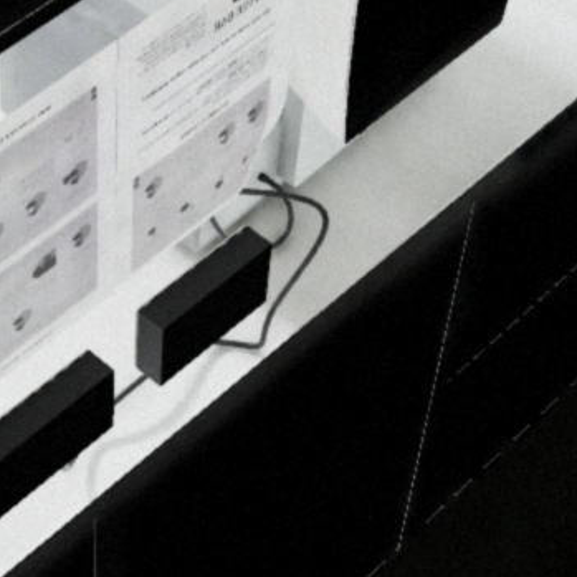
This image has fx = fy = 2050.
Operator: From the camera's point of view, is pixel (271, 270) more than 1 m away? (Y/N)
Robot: Y
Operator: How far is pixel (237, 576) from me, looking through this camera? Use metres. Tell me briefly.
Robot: Close to 2.43 m.
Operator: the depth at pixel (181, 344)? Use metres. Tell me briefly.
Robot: 1.86 m from the camera.
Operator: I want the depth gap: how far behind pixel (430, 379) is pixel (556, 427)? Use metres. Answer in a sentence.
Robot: Depth difference is 0.65 m.
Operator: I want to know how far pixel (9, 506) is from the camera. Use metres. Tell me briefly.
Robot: Roughly 1.77 m from the viewpoint.
